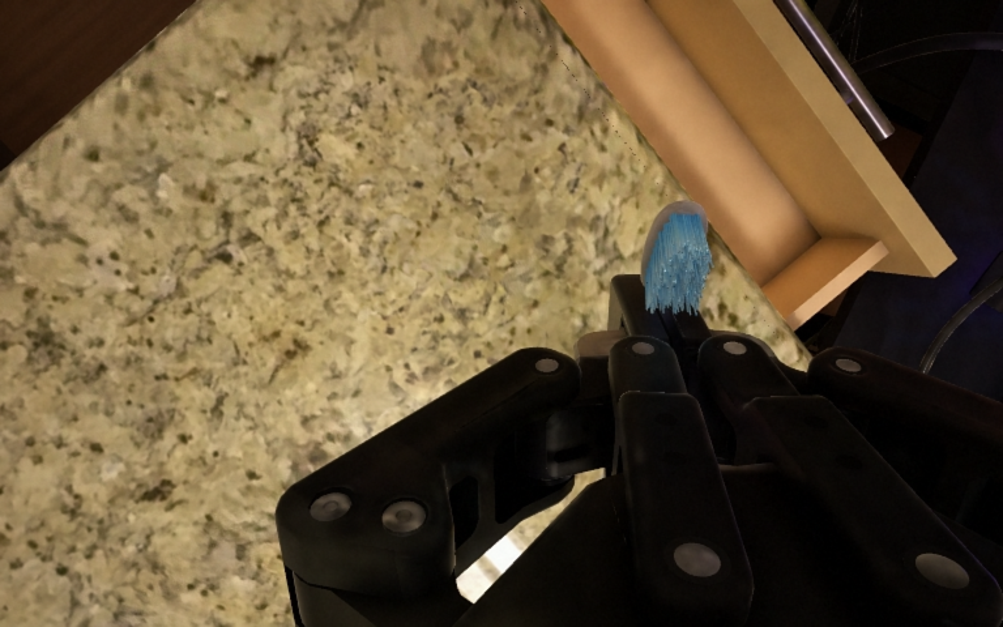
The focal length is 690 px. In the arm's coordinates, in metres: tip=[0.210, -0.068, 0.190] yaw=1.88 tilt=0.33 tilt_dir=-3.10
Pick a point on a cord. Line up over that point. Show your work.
Cord: pixel (987, 294)
Spot straight below the gripper: (549, 267)
Error right in the image ≈ 0.291 m
Error up in the image ≈ -0.022 m
Image right, in the arm's axes = (cos(yaw), sin(yaw)) = (cos(1.88), sin(1.88)) = (-0.304, 0.953)
Image up, in the arm's axes = (-sin(yaw), cos(yaw)) = (-0.953, -0.304)
Move = error right · image right + error up · image up = 0.291 · (-0.304, 0.953) + (-0.022) · (-0.953, -0.304) = (-0.067, 0.284) m
Goal = tip + move = (0.210, -0.068) + (-0.067, 0.284) = (0.143, 0.216) m
Distance to move = √((-0.067)² + 0.284²) = 0.292 m
Lined up before the move (within 0.02 m)? 0.292 ≥ 0.02, so no
